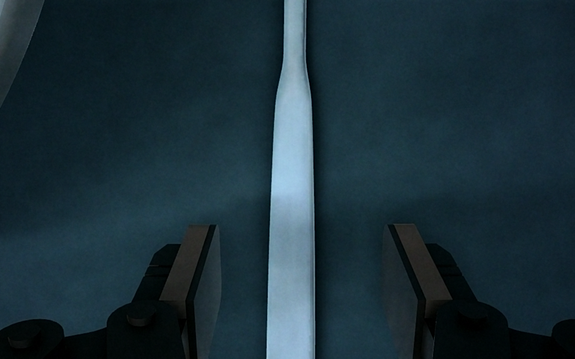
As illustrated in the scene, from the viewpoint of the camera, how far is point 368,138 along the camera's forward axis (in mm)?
164

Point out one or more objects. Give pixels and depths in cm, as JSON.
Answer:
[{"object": "light blue toothbrush", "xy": [291, 255], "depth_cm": 17.0}]

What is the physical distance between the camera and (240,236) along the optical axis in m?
0.180

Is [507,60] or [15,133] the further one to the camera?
[15,133]

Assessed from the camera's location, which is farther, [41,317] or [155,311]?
[41,317]

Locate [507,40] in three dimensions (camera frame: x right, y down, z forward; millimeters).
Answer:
(55, -35, 151)

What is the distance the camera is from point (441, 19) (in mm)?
151

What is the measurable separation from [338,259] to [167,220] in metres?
0.053

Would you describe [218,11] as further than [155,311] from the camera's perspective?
Yes

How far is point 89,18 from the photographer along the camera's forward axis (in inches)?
6.40

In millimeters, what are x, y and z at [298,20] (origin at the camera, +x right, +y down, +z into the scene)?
(3, -40, 150)

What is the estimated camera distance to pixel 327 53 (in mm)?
158

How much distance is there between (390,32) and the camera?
0.154 metres

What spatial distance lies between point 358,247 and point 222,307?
48 millimetres

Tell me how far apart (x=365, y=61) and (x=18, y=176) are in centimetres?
10.9

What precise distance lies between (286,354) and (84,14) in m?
0.114

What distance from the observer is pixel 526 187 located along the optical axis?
0.163 m

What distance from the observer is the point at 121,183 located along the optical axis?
0.178m
